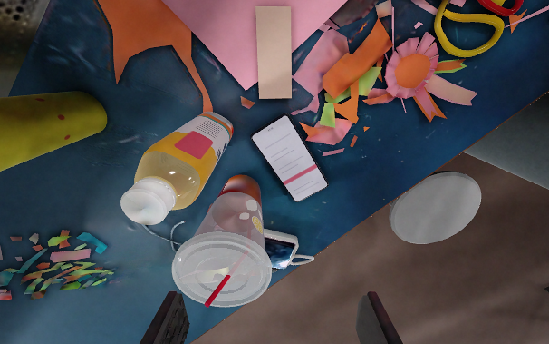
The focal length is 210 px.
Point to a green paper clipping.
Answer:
[327,115]

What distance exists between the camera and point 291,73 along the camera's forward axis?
304 millimetres

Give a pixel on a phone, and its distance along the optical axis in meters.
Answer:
(306, 182), 0.383 meters

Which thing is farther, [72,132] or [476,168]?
[476,168]

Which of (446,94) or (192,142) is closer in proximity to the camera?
(192,142)

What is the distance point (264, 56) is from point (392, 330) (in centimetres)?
31.3

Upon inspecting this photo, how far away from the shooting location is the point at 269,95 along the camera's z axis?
31.7cm

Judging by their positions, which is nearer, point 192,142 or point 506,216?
point 192,142

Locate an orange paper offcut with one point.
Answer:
[135, 9]

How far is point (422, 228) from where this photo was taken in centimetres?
83.5

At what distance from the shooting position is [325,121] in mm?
338

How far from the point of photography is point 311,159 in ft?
1.19

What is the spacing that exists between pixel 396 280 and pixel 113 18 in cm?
206.1

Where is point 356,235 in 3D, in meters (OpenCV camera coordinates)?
(0.554, 0.425, 1.421)

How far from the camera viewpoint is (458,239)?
4.757 ft

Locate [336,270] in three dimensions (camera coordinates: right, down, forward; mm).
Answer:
(462, 731, 1570)

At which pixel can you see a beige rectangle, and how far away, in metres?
[269, 25], 0.278 metres

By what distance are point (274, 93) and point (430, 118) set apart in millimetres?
252

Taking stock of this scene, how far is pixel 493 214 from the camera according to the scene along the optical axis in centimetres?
136.1

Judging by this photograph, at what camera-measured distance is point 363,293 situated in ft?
5.55

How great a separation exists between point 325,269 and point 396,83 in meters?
1.52
